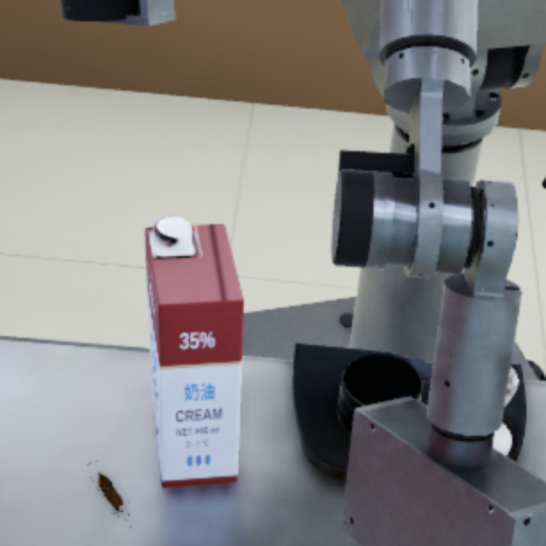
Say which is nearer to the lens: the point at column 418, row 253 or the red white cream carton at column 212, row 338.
The point at column 418, row 253.

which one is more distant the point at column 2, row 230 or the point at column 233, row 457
The point at column 2, row 230.

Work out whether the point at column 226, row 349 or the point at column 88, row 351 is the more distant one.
The point at column 88, row 351.

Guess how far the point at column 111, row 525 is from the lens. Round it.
1.06 metres.

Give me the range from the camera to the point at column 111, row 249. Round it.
2.57 metres.

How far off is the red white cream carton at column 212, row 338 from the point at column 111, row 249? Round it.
1.59 metres.

